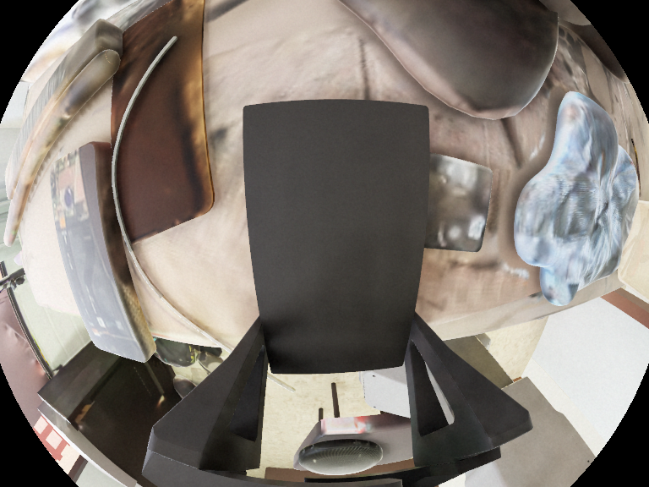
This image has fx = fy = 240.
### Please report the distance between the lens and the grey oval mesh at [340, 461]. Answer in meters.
Approximately 0.634 m

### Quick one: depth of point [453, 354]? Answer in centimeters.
Approximately 7.3 cm

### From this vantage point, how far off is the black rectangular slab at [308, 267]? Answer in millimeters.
Approximately 94 mm

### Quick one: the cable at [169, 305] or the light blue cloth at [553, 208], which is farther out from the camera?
The cable

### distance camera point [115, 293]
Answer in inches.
Approximately 4.4 in

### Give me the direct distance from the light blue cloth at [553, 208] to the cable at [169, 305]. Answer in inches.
Approximately 9.5 in

